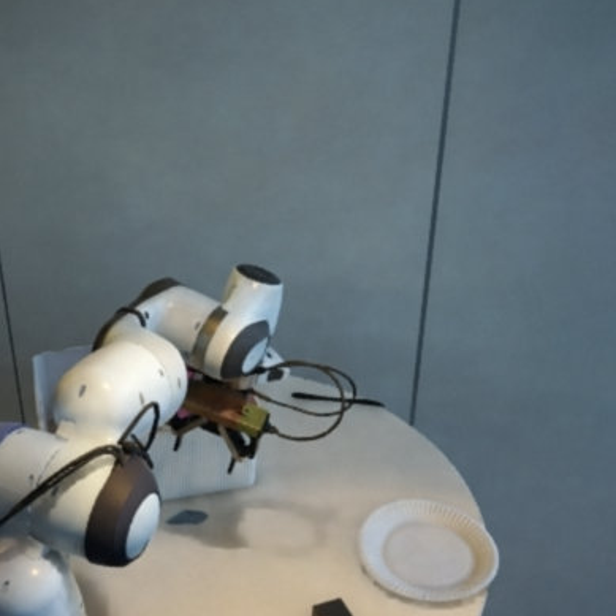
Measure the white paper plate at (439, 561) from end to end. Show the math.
Actual size ≈ 22.6 cm
Edges: (357, 550), (496, 550)
Apparent size = 496 - 357 = 139 px
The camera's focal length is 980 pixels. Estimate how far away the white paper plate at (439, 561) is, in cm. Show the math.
Distance from the camera = focal length * actual size / apparent size = 980 * 22.6 / 139 = 159.3 cm
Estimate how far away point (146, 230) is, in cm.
219.7
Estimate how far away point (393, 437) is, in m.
1.877
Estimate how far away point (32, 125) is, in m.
2.105
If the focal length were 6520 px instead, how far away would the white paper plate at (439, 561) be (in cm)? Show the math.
Distance from the camera = focal length * actual size / apparent size = 6520 * 22.6 / 139 = 1060.1 cm
